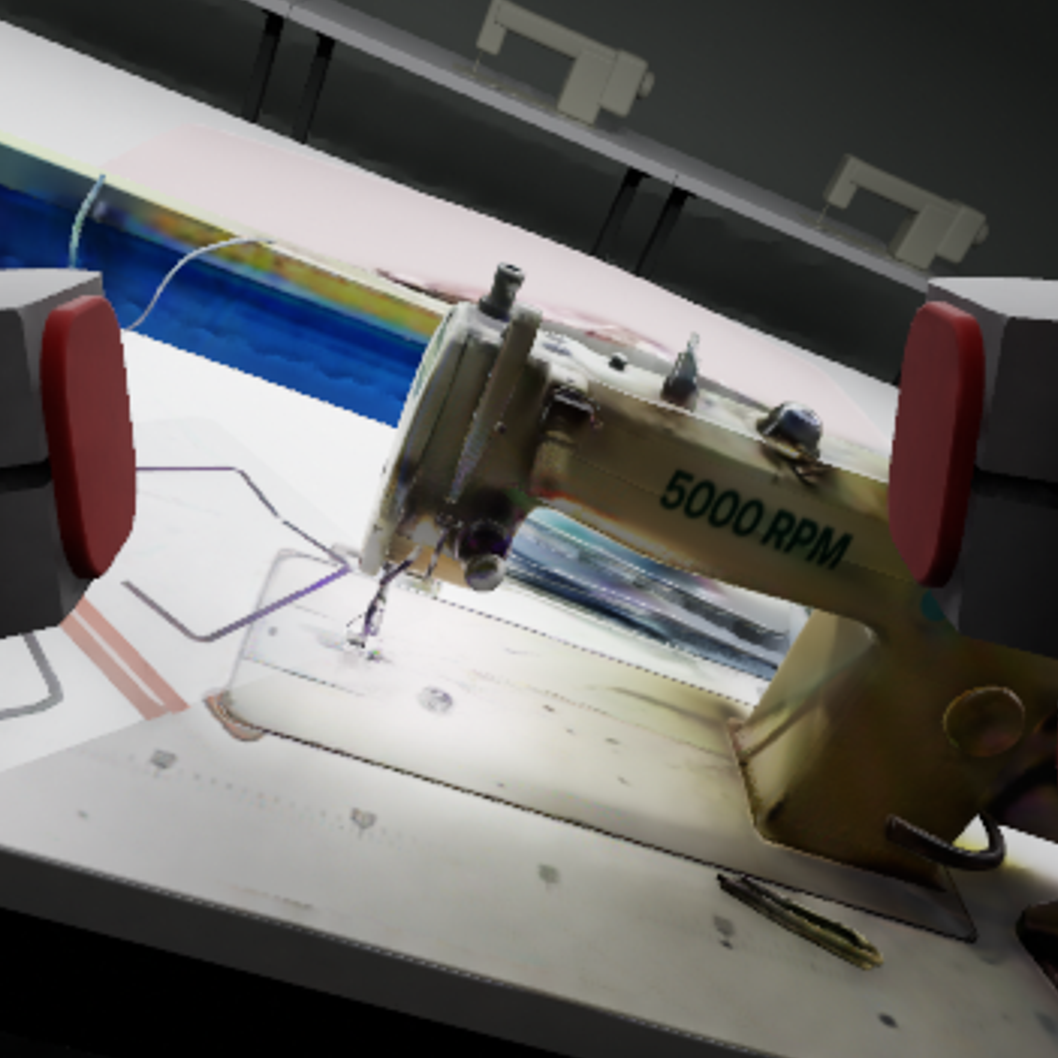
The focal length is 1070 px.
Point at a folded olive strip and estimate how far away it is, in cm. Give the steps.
Pixel: (860, 947)
Edges: (717, 879), (882, 962)
Apparent size = √((882 - 717)² + (962 - 879)²) = 185 px
Real size ≈ 10.0 cm
Depth = focal length · real size / apparent size = 1070 · 10.0 / 185 = 57.8 cm
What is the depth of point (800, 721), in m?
0.653
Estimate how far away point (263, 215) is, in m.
1.259
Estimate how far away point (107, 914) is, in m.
0.468
